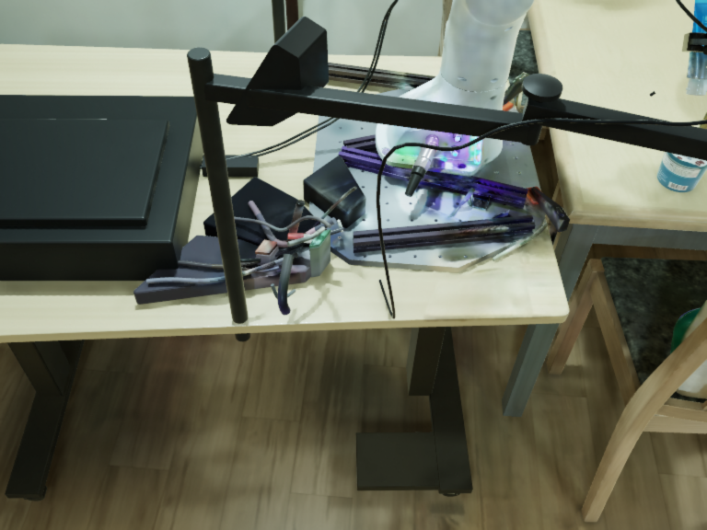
camera to pixel [468, 262] distance pls
[a] 1.90 m
[b] 3.20 m
[c] 1.13 m
[c] 1.13 m
What depth would a depth sensor at the camera report for pixel [421, 325]?
[a] 1.08 m
[b] 2.65 m
[c] 0.69 m
[d] 1.70 m
[a] 1.08 m
Give the 3D distance separating pixel [421, 325] and pixel [550, 231].
[a] 0.04 m
[b] 0.07 m
[c] 0.15 m
[d] 0.30 m
[d] 0.30 m
How far is pixel [356, 13] from me, looking through this camera?
[a] 0.65 m
[b] 2.46 m
[c] 4.81 m
[d] 1.26 m
[b] 2.46 m
How distant is pixel [468, 262] from pixel [460, 320]?
[a] 0.05 m
[b] 0.10 m
[b] 0.10 m
Give me the depth of pixel [267, 383].
[a] 3.89 m
[b] 1.94 m
[c] 0.97 m
[d] 7.81 m
[b] 1.94 m
